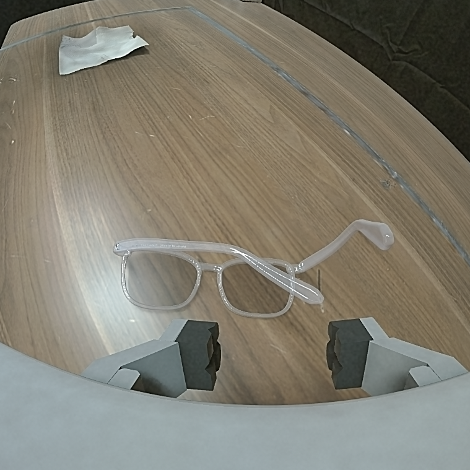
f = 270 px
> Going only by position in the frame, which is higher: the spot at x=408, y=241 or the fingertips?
the spot at x=408, y=241
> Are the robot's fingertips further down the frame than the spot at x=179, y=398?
no
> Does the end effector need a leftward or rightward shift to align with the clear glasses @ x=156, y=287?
left
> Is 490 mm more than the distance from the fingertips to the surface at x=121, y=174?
yes
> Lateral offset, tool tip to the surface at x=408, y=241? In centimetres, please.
right 15.2 cm
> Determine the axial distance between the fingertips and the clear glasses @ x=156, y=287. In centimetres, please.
about 9.2 cm
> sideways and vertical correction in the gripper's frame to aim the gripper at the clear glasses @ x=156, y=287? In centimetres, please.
left 8.3 cm; down 1.9 cm
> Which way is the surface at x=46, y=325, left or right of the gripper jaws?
left
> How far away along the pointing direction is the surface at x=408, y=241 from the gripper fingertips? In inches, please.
about 7.5 in
